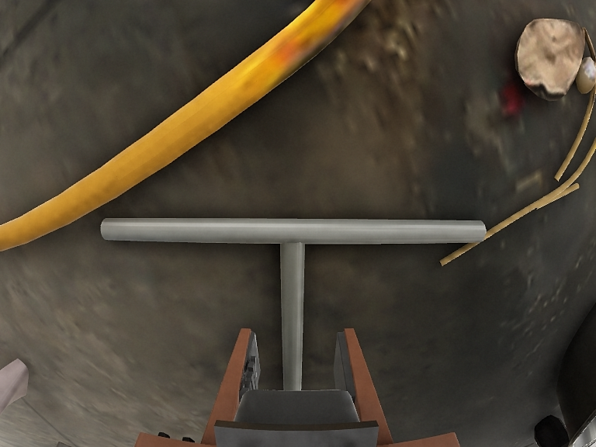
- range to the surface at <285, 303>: 0.130m.
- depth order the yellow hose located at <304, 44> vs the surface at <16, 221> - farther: The surface at <16, 221>.
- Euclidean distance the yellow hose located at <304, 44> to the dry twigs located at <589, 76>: 0.152m.
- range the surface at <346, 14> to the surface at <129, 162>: 0.095m.
